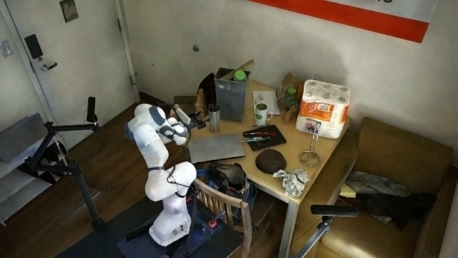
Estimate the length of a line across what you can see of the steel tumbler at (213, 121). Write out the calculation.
Actual span ≈ 19.7 cm
Edges: (213, 104), (213, 132)
Span in the image = 132 - 104 = 28 px
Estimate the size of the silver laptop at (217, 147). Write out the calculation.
Actual span ≈ 34.7 cm
Edges: (189, 152), (241, 144)
Span in the image = √((241 - 189)² + (152 - 144)²) = 53 px
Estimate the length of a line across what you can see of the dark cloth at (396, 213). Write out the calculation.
Actual span ≈ 19.4 cm
Edges: (396, 196), (396, 227)
Span in the image = 227 - 196 = 31 px
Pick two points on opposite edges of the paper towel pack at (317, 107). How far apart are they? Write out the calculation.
Actual span ≈ 29.8 cm
Edges: (300, 104), (346, 113)
Span in the image = √((346 - 300)² + (113 - 104)²) = 47 px
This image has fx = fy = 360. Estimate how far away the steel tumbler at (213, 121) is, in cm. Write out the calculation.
Distance from the camera = focal length · actual span / span in the image = 360 · 19.7 / 28 = 253.3 cm
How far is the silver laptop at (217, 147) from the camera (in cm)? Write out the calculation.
Distance from the camera = focal length · actual span / span in the image = 360 · 34.7 / 53 = 235.7 cm
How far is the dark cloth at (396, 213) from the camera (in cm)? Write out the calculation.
Distance from the camera = focal length · actual span / span in the image = 360 · 19.4 / 31 = 225.3 cm
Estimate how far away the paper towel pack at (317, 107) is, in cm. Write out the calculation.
Distance from the camera = focal length · actual span / span in the image = 360 · 29.8 / 47 = 228.3 cm
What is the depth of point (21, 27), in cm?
261.2
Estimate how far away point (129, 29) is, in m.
3.50
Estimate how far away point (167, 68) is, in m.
3.51
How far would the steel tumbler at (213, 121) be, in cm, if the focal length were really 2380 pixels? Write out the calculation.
Distance from the camera = focal length · actual span / span in the image = 2380 · 19.7 / 28 = 1674.5 cm
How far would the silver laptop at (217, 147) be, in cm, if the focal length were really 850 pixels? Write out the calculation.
Distance from the camera = focal length · actual span / span in the image = 850 · 34.7 / 53 = 556.5 cm
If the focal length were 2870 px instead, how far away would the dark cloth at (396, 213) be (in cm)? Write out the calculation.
Distance from the camera = focal length · actual span / span in the image = 2870 · 19.4 / 31 = 1796.1 cm
